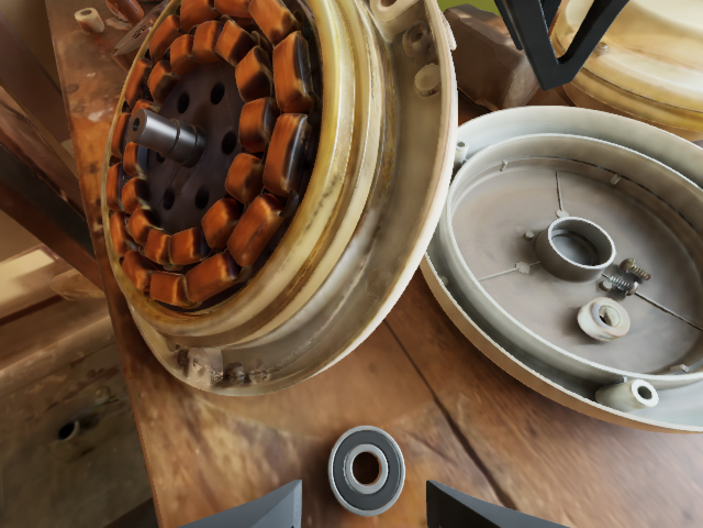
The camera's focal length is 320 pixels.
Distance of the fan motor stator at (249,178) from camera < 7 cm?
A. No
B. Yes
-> A
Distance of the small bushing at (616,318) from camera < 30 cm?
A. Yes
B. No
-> A
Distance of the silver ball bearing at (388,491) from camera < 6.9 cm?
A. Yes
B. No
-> B
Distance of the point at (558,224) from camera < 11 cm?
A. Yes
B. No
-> B
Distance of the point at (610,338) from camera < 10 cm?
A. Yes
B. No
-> B
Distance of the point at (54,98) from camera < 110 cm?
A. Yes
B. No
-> A
